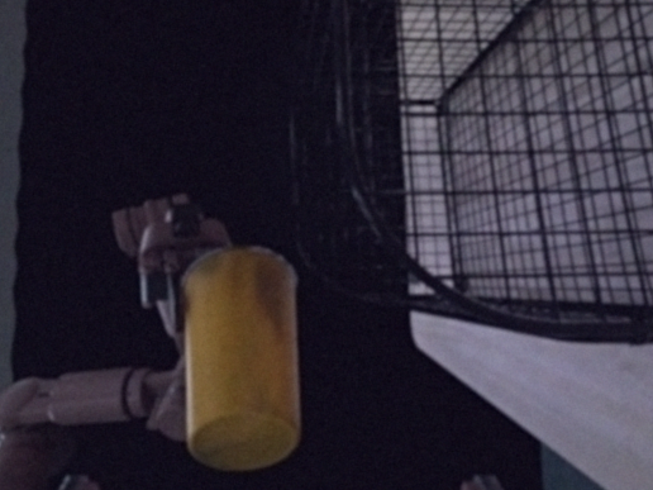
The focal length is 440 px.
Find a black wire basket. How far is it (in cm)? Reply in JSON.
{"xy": [563, 326], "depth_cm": 12.4}
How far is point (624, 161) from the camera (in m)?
0.223
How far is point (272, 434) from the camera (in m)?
0.236
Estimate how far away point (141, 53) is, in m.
1.477
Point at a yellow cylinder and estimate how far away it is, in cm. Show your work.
Position in the image: (230, 350)
Endpoints: (187, 358), (297, 356)
Apparent size = √((297 − 187)² + (358 − 356)²) = 110 px
Real size ≈ 6.6 cm
Depth = focal length × real size ÷ apparent size = 440 × 6.6 ÷ 110 = 26.4 cm
